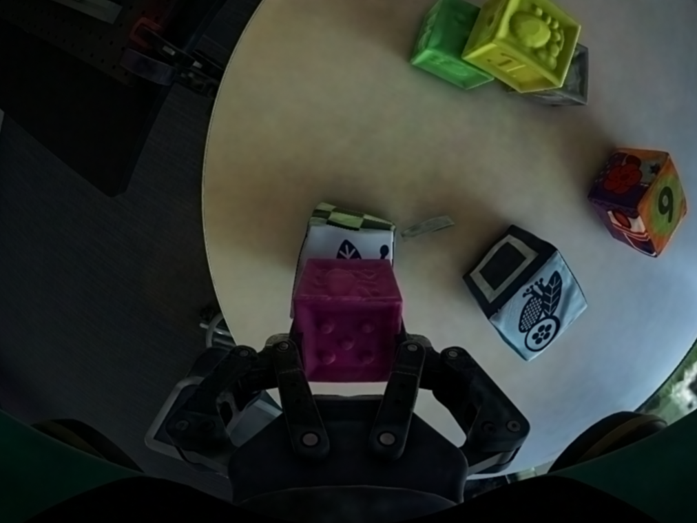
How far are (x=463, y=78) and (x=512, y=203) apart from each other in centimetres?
12.8

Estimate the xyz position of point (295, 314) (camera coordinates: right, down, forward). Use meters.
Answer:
(-0.026, 0.026, 0.156)

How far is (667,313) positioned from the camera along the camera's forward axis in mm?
341

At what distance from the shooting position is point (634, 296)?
32.6 centimetres

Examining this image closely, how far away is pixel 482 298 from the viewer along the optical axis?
25.8 cm

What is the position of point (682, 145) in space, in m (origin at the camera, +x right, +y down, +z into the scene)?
(0.450, -0.157, 0.242)

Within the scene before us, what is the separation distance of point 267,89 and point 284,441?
262 millimetres

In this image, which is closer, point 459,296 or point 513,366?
point 459,296

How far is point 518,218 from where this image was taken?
0.945 feet

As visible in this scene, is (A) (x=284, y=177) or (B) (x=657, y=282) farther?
(B) (x=657, y=282)

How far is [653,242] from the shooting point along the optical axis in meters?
0.210

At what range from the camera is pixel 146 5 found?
24.1cm

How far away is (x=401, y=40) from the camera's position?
228 mm

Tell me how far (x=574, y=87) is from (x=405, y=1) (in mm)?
161

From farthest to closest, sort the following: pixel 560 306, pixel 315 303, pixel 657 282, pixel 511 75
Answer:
pixel 657 282
pixel 560 306
pixel 511 75
pixel 315 303

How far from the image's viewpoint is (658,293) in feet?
1.069

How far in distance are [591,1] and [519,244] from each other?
0.972 feet
